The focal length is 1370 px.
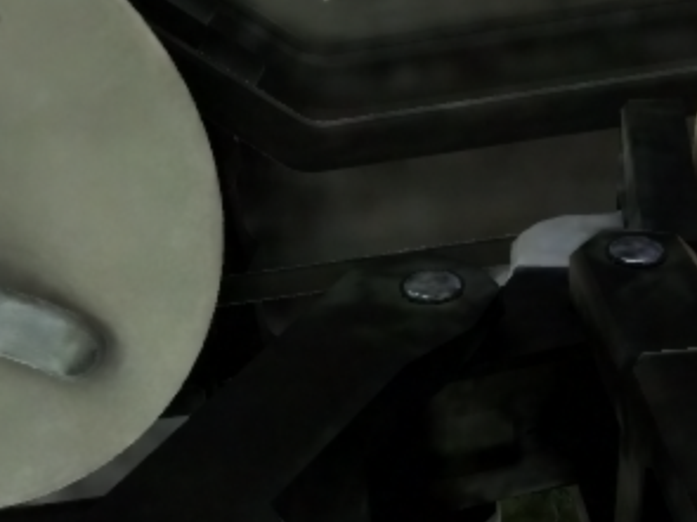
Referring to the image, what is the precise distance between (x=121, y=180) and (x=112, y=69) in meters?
0.033

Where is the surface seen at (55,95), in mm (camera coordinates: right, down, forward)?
(-83, -47, 397)

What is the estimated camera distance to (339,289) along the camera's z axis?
0.395ft

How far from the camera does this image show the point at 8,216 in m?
0.411

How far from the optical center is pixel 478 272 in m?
0.122

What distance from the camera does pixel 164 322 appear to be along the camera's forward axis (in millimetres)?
420

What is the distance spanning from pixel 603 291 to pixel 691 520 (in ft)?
0.106

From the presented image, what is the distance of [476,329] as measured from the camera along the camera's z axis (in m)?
0.116

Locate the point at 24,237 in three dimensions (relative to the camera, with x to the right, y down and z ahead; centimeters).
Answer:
(-9.5, -0.7, 41.3)

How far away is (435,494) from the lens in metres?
0.125

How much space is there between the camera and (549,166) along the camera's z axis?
470 mm

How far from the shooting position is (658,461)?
9.6 cm

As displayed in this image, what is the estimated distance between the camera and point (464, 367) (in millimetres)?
120

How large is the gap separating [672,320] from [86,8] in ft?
0.990

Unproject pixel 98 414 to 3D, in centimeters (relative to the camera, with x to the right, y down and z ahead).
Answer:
(-7.7, 4.7, 43.3)
